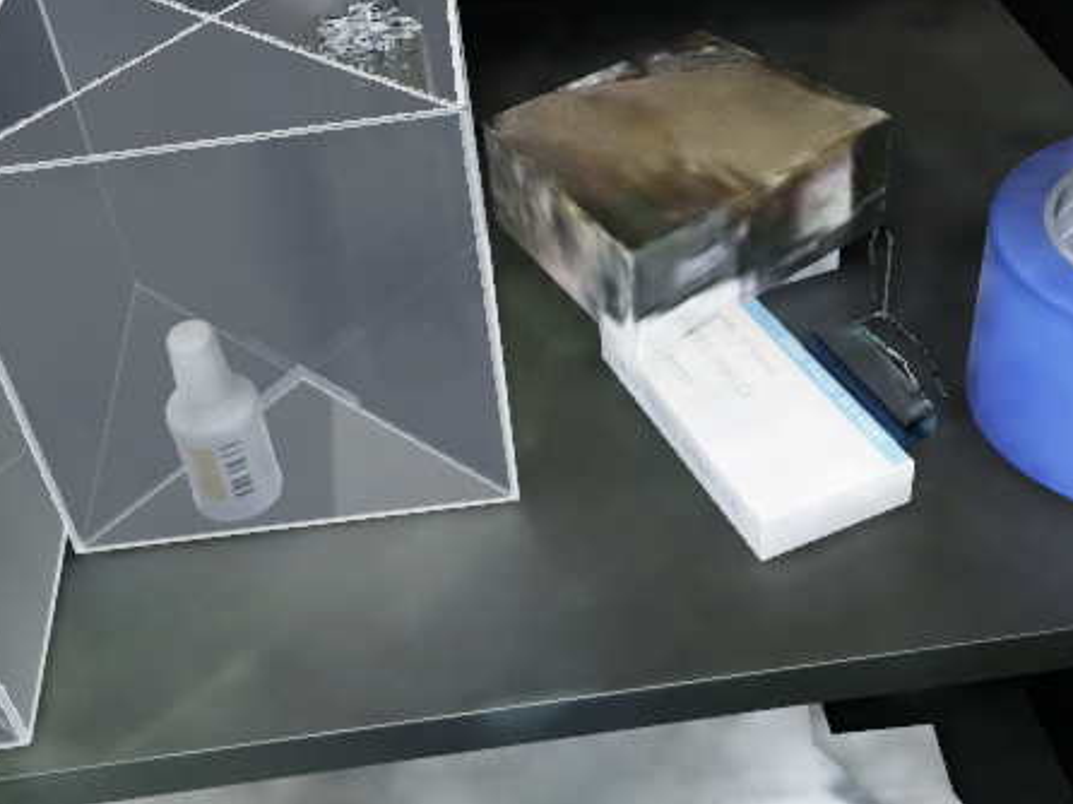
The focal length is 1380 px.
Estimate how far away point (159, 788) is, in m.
0.41
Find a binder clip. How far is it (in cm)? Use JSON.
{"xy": [913, 415], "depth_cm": 45.1}
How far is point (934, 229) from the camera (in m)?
0.54
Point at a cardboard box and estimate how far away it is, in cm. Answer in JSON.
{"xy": [674, 215], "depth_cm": 45.9}
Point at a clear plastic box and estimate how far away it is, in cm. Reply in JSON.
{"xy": [335, 343], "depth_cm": 41.4}
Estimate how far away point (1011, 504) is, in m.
0.43
